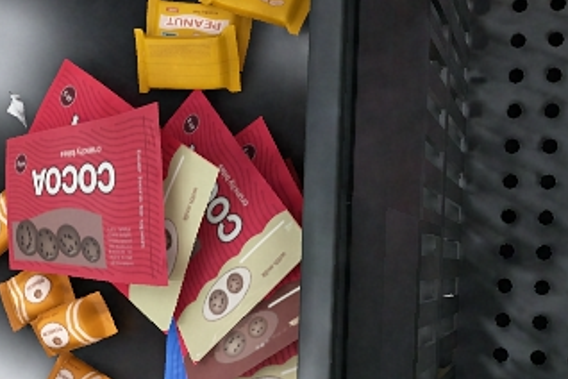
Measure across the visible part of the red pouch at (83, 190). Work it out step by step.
True size ~ 9.9 cm
Edges: (80, 123), (88, 278)
Size in the image = sqrt((88 - 80)**2 + (278 - 123)**2) = 155 px
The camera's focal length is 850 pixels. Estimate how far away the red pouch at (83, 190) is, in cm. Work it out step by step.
Depth = focal length * true size / size in the image = 850 * 9.9 / 155 = 54.3 cm
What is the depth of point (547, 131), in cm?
49.5
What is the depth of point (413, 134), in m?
0.33
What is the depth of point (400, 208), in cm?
31.3
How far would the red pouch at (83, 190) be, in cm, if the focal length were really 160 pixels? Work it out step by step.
Depth = focal length * true size / size in the image = 160 * 9.9 / 155 = 10.2 cm
